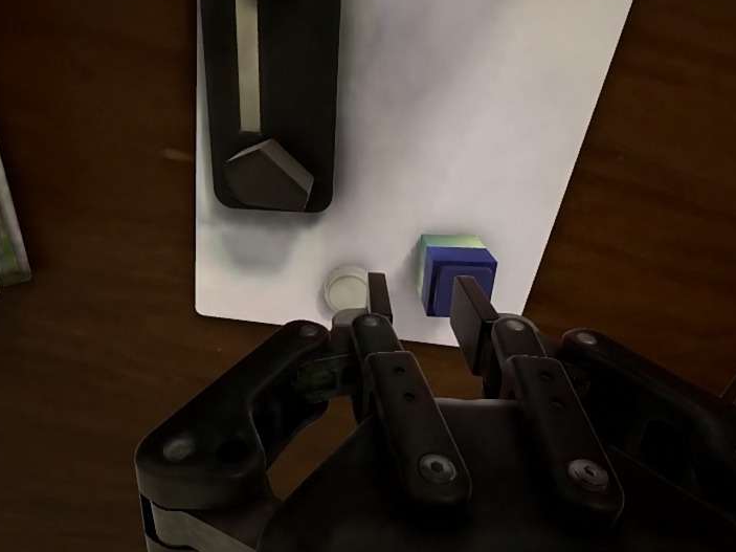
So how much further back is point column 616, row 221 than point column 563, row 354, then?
129 millimetres
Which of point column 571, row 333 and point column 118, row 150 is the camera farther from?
Point column 118, row 150
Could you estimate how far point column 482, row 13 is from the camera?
200 millimetres
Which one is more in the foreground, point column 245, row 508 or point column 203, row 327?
Point column 245, row 508
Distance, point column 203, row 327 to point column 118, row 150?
115 millimetres
